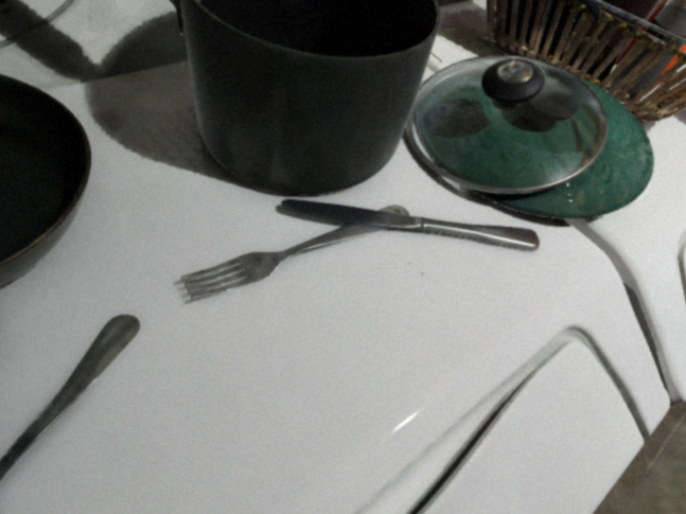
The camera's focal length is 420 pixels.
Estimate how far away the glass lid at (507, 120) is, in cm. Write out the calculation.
True size ≈ 12.6 cm
Endpoints: (503, 193), (511, 55)
Size in pixels = √((511 - 503)² + (193 - 55)²) = 138 px
Depth = focal length · true size / size in pixels = 420 · 12.6 / 138 = 38.3 cm
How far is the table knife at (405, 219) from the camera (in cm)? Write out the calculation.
True size ≈ 22.3 cm
Endpoints: (282, 201), (539, 240)
Size in pixels = √((539 - 282)² + (240 - 201)²) = 260 px
Depth = focal length · true size / size in pixels = 420 · 22.3 / 260 = 36.0 cm
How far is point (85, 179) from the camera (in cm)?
27.6
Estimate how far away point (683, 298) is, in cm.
42.7
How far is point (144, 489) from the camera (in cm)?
22.5
